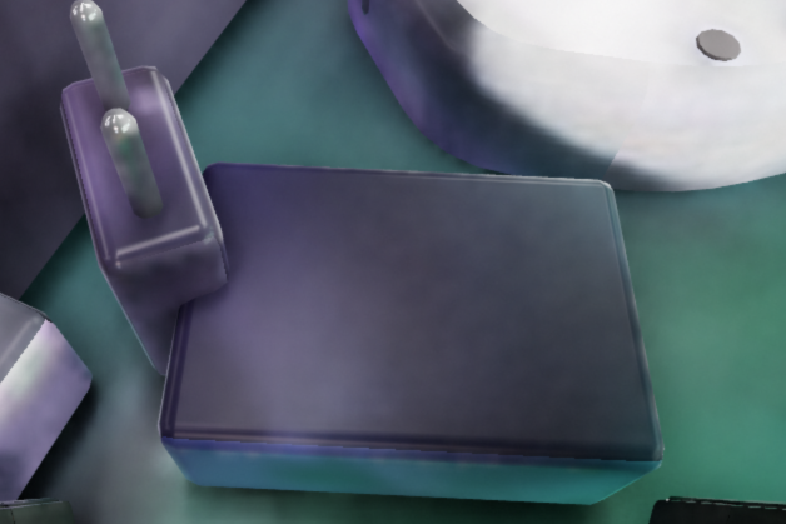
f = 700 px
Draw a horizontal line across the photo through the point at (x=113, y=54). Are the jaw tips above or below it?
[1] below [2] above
1
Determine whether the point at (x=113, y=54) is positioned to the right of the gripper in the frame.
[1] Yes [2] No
2
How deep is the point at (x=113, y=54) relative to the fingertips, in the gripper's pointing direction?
16 mm
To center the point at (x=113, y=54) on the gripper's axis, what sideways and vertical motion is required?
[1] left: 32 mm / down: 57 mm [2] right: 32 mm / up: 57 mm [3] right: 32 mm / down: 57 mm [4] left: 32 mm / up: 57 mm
4
